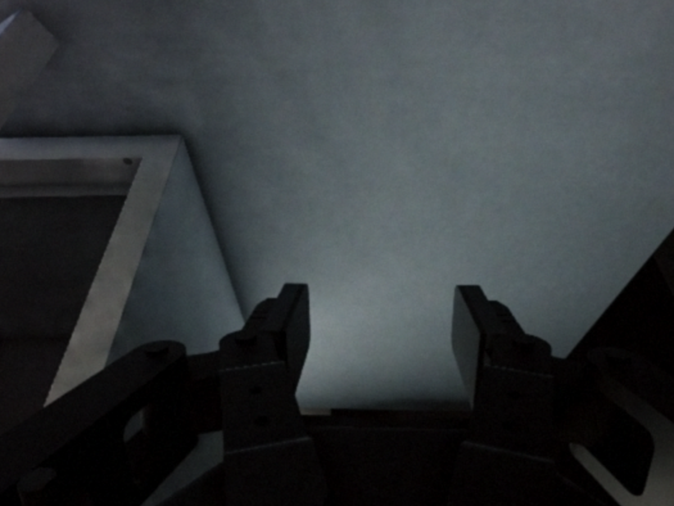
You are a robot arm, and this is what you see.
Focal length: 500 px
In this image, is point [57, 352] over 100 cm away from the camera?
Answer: Nope.
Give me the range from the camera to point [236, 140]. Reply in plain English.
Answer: Point [236, 140] appears at a camera distance of 32.9 cm.
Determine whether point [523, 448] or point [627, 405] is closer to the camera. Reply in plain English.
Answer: Depth-wise, of point [523, 448] and point [627, 405], the nearer is point [523, 448].
